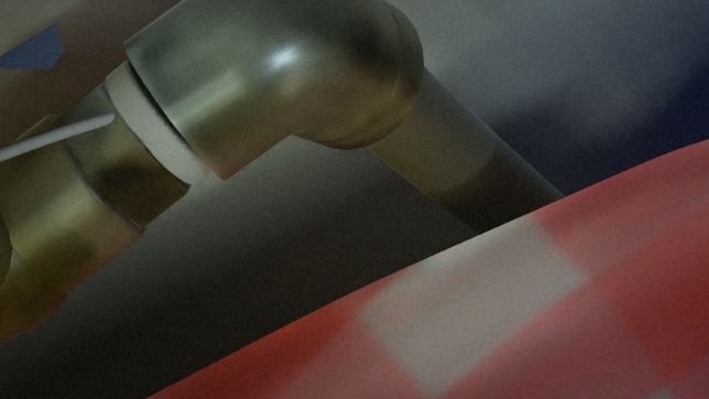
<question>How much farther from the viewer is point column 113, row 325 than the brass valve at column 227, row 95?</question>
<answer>Approximately 19.2 cm.</answer>
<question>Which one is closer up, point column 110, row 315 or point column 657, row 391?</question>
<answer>Going with point column 657, row 391.</answer>
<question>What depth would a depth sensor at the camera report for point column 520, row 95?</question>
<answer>Roughly 51.2 cm from the viewpoint.</answer>
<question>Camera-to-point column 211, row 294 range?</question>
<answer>About 54.7 cm.</answer>
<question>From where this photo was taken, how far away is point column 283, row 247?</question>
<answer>The camera is 53.8 cm from point column 283, row 247.</answer>
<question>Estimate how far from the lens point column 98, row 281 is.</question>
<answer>Estimated at 50.7 cm.</answer>
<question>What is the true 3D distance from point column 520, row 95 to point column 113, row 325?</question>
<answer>Close to 12.5 cm.</answer>
